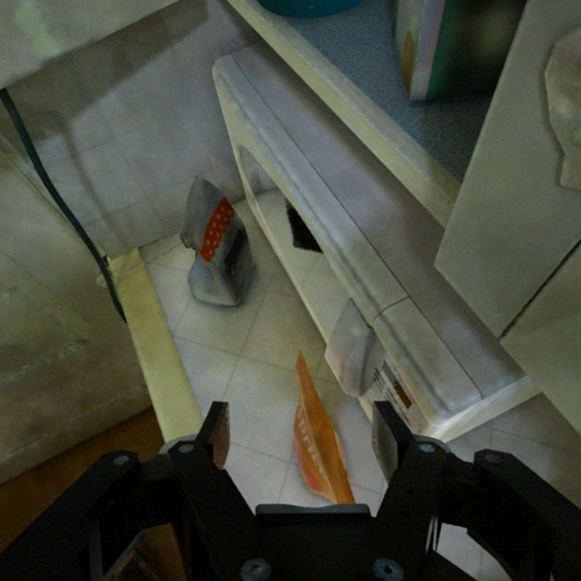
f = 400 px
Operator: So how far away from us is the silver bag at (204, 209) in this picture? Measure in centimetres.
Robot: 48.5cm
Operator: How far would I have to move to get from the silver bag at (204, 209) to the orange packet at (313, 462) in a straight line? Measure in centimetres.
Robot: 30.8cm
Operator: What's the distance to the orange packet at (313, 462) from the camera position? Measure in centimetres.
Robot: 39.7cm
Operator: the depth at pixel (252, 122)? Measure in centimetres.
Robot: 40.4cm
Operator: At what distance from the camera does pixel (60, 430) appear? Measure in centimetres.
Robot: 129.5cm
Operator: Depth-wise, pixel (458, 235) or pixel (304, 288): which comes first?
Robot: Pixel (458, 235)
Operator: I want to know how far pixel (243, 457) is from the camera. Measure in centimetres.
Robot: 48.7cm
